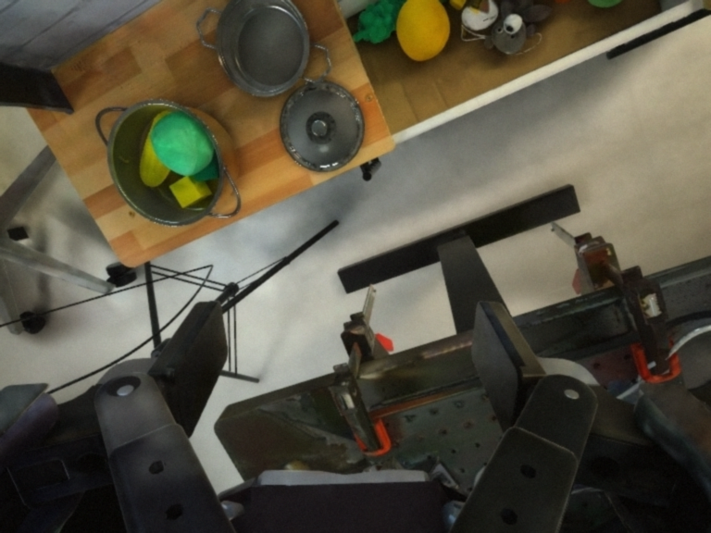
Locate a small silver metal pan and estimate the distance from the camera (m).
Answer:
[264,54], 0.462 m

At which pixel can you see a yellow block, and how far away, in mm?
(188, 192), 492 mm

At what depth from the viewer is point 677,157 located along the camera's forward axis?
0.951 meters

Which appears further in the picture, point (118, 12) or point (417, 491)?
point (118, 12)

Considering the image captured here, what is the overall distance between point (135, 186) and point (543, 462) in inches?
20.89

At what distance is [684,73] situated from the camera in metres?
0.899

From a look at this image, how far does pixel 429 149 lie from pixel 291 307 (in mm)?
576

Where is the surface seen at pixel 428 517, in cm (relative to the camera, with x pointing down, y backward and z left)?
(3.9, -6.5, -1.1)

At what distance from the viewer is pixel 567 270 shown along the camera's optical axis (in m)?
1.066

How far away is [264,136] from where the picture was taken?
49.1 cm

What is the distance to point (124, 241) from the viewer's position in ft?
1.838

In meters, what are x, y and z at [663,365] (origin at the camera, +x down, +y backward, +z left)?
(0.082, -0.346, -0.255)

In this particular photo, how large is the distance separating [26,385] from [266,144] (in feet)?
1.451

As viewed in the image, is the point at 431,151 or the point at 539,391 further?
the point at 431,151

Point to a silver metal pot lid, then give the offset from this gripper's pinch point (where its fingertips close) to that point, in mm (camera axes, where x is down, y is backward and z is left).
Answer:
[337,134], offset (-166, -330, 18)

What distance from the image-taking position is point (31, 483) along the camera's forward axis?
0.084 m

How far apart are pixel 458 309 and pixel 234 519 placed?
64.8 centimetres

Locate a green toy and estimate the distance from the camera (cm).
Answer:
[180, 154], 43.2 cm

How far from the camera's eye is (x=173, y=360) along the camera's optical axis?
100 mm

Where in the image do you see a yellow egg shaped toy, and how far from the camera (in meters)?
(420, 38), 0.475 meters

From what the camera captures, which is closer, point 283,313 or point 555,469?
point 555,469

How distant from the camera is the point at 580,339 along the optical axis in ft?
1.246
